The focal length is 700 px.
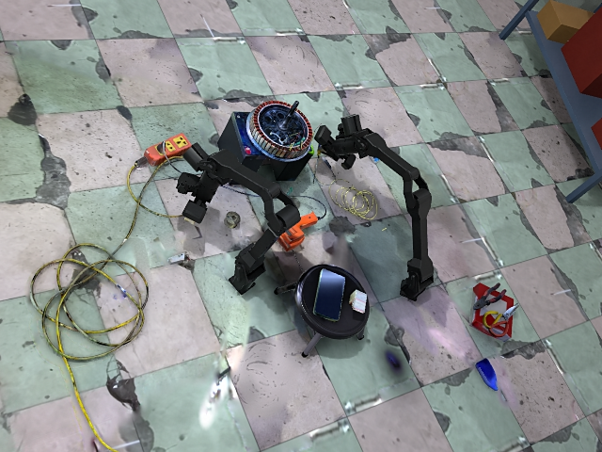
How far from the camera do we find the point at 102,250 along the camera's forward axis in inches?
80.38

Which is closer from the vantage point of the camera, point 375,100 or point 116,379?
point 116,379

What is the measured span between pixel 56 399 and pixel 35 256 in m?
0.414

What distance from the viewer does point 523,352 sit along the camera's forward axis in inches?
98.84

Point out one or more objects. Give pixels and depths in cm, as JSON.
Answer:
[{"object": "yellow extension cord", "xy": [85, 358], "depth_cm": 184.3}, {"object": "round black stool", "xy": [343, 330], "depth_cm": 209.4}, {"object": "snips", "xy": [506, 314], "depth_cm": 250.4}, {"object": "dark blue phone", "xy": [330, 297], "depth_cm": 212.0}, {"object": "blue pointed slab", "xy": [481, 366], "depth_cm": 237.3}, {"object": "motor stator", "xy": [278, 139], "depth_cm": 226.4}]

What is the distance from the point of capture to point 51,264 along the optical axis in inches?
76.97

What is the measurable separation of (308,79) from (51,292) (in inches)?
54.44

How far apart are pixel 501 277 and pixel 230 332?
1.148 m

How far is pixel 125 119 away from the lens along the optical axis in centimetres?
232.9

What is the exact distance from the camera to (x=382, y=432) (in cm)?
210.5

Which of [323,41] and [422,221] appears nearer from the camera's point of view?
[422,221]

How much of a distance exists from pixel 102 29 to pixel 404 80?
1301 mm

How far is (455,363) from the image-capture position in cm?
236.0

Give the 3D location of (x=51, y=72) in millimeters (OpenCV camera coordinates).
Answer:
(-822, -503, 2303)

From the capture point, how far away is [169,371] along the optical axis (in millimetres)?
1933

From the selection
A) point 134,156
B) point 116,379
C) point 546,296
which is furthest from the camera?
point 546,296

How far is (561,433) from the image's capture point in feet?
7.824

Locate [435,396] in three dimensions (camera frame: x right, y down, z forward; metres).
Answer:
(0.435, 0.550, 2.254)
